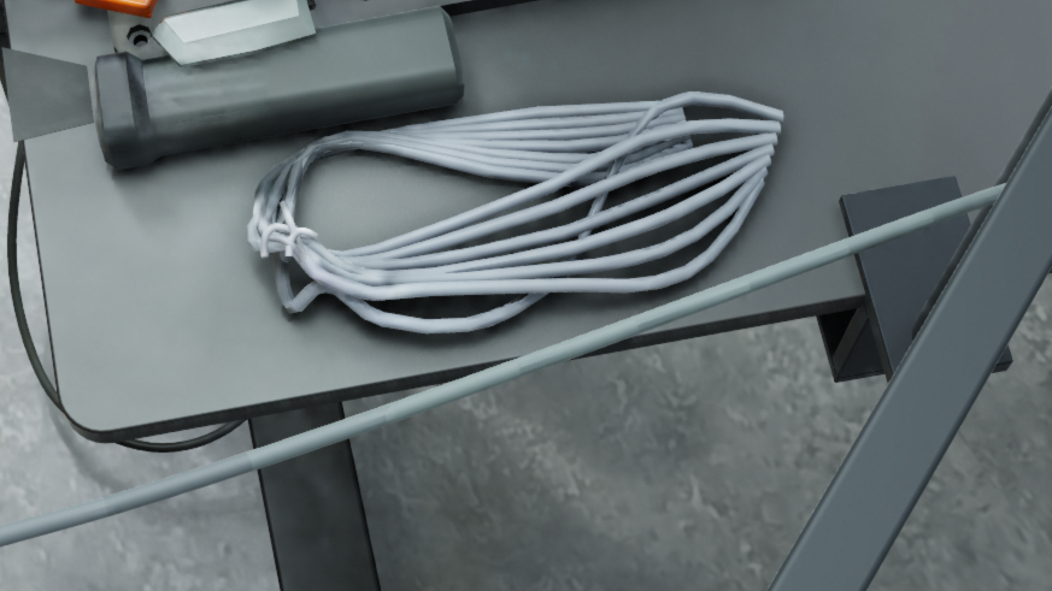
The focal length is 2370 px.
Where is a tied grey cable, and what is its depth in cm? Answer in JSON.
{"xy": [624, 130], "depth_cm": 102.7}
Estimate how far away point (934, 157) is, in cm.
102.6
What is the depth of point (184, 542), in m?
1.72
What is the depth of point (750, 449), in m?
1.73
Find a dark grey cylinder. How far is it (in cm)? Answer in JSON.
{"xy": [239, 66], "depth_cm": 102.1}
